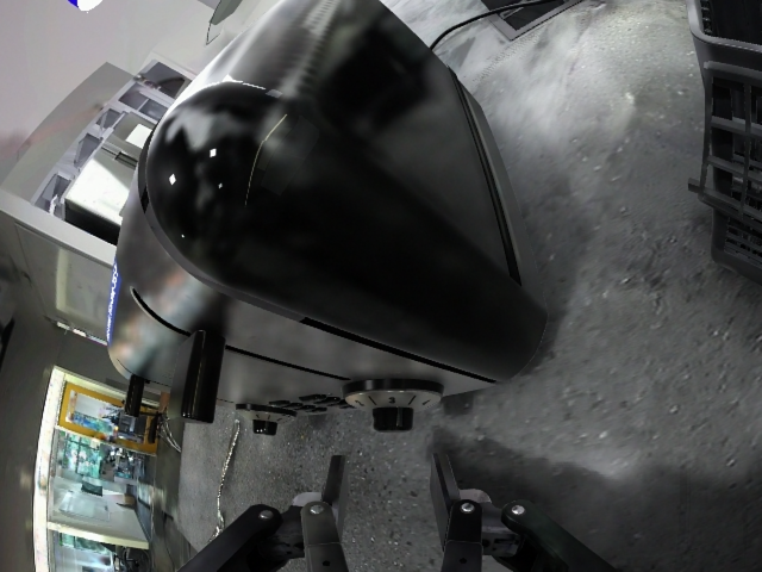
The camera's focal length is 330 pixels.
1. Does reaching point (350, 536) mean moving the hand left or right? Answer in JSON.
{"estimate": "left"}
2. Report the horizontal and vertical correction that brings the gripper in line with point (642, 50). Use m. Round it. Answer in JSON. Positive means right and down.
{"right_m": 0.20, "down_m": -0.27}
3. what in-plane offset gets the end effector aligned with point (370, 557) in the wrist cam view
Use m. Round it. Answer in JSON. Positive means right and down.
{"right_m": -0.01, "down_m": 0.10}
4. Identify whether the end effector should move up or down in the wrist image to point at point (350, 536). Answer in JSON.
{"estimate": "down"}
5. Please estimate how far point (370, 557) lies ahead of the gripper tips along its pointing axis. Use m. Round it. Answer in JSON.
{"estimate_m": 0.02}
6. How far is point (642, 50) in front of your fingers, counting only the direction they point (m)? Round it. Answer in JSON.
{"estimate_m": 0.03}
